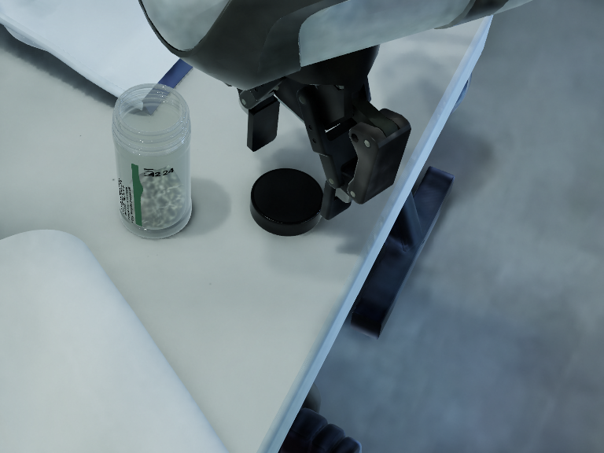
The estimated width of the small clear jar near column 138, row 138 is 4.6 cm.
The camera sees the small black disc near column 274, row 202 at a depth of 69.4 cm.
